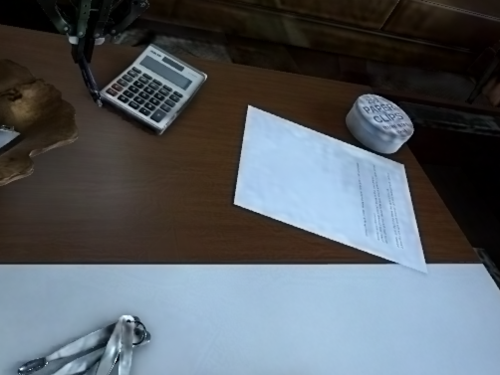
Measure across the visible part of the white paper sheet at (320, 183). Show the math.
Actual size ~ 27.7 cm
Edges: (241, 154), (415, 218)
Size in pixels = sqrt((415 - 241)**2 + (218 - 154)**2) = 185 px
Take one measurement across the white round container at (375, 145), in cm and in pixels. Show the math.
Actual size ~ 9.7 cm
Edges: (345, 118), (395, 151)
Size in pixels = sqrt((395 - 345)**2 + (151 - 118)**2) = 60 px
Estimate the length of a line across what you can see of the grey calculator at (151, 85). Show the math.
Actual size ~ 10.3 cm
Edges: (125, 70), (186, 107)
Size in pixels = sqrt((186 - 125)**2 + (107 - 70)**2) = 71 px
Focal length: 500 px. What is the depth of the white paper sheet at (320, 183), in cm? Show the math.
Depth = focal length * actual size / size in pixels = 500 * 27.7 / 185 = 74.9 cm
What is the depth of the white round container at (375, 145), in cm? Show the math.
Depth = focal length * actual size / size in pixels = 500 * 9.7 / 60 = 80.8 cm
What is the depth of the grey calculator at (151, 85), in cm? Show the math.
Depth = focal length * actual size / size in pixels = 500 * 10.3 / 71 = 72.5 cm
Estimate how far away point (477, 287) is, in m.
0.678
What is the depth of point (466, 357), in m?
0.589
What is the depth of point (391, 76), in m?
1.981
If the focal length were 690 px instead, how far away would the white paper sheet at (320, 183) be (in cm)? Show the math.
Depth = focal length * actual size / size in pixels = 690 * 27.7 / 185 = 103.3 cm
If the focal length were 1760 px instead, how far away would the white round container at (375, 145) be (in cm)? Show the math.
Depth = focal length * actual size / size in pixels = 1760 * 9.7 / 60 = 284.5 cm
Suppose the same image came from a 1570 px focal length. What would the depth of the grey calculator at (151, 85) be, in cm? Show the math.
Depth = focal length * actual size / size in pixels = 1570 * 10.3 / 71 = 227.8 cm
